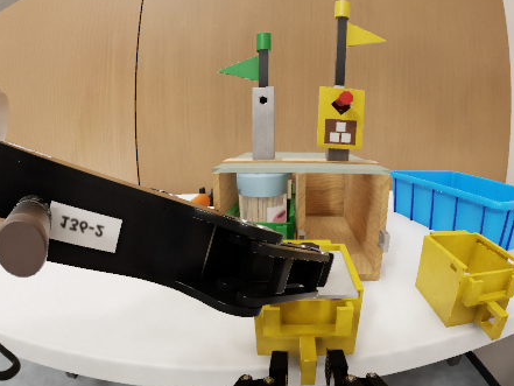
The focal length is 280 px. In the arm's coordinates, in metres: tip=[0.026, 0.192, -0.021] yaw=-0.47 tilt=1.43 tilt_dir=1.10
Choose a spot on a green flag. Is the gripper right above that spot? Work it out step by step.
Green flag: at (260, 71)
Where the gripper would land: (306, 365)
Error right in the image ~ -0.040 m
Error up in the image ~ 0.152 m
Image right, in the arm's axes = (cos(yaw), sin(yaw)) = (cos(-0.47), sin(-0.47)) = (0.892, -0.453)
Image up, in the arm's axes = (-sin(yaw), cos(yaw)) = (0.453, 0.892)
Move = error right * image right + error up * image up = -0.040 * (0.892, -0.453) + 0.152 * (0.453, 0.892) = (0.033, 0.154) m
Goal = tip + move = (0.026, 0.192) + (0.033, 0.154) = (0.059, 0.346) m
Distance to move = sqrt(0.033**2 + 0.154**2) = 0.157 m
Lined up (within 0.02 m)? 0.157 >= 0.02, so no
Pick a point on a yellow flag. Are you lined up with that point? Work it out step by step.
Yellow flag: at (347, 35)
Where the gripper would land: (306, 365)
Error right in the image ~ 0.042 m
Error up in the image ~ 0.155 m
Image right, in the arm's axes = (cos(yaw), sin(yaw)) = (cos(-0.47), sin(-0.47)) = (0.892, -0.453)
Image up, in the arm's axes = (-sin(yaw), cos(yaw)) = (0.453, 0.892)
Move = error right * image right + error up * image up = 0.042 * (0.892, -0.453) + 0.155 * (0.453, 0.892) = (0.108, 0.119) m
Goal = tip + move = (0.026, 0.192) + (0.108, 0.119) = (0.134, 0.311) m
Distance to move = sqrt(0.108**2 + 0.119**2) = 0.161 m
Lined up (within 0.02 m)? 0.161 >= 0.02, so no
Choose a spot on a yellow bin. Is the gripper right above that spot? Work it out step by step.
Yellow bin: at (437, 254)
Where the gripper would land: (306, 365)
Error right in the image ~ 0.103 m
Error up in the image ~ 0.066 m
Image right, in the arm's axes = (cos(yaw), sin(yaw)) = (cos(-0.47), sin(-0.47)) = (0.892, -0.453)
Image up, in the arm's axes = (-sin(yaw), cos(yaw)) = (0.453, 0.892)
Move = error right * image right + error up * image up = 0.103 * (0.892, -0.453) + 0.066 * (0.453, 0.892) = (0.122, 0.012) m
Goal = tip + move = (0.026, 0.192) + (0.122, 0.012) = (0.148, 0.204) m
Distance to move = sqrt(0.122**2 + 0.012**2) = 0.123 m
Lined up (within 0.02 m)? 0.123 >= 0.02, so no
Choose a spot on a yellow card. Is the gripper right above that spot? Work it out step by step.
Yellow card: at (330, 137)
Where the gripper would land: (306, 365)
Error right in the image ~ 0.023 m
Error up in the image ~ 0.133 m
Image right, in the arm's axes = (cos(yaw), sin(yaw)) = (cos(-0.47), sin(-0.47)) = (0.892, -0.453)
Image up, in the arm's axes = (-sin(yaw), cos(yaw)) = (0.453, 0.892)
Move = error right * image right + error up * image up = 0.023 * (0.892, -0.453) + 0.133 * (0.453, 0.892) = (0.081, 0.108) m
Goal = tip + move = (0.026, 0.192) + (0.081, 0.108) = (0.107, 0.300) m
Distance to move = sqrt(0.081**2 + 0.108**2) = 0.135 m
Lined up (within 0.02 m)? 0.135 >= 0.02, so no
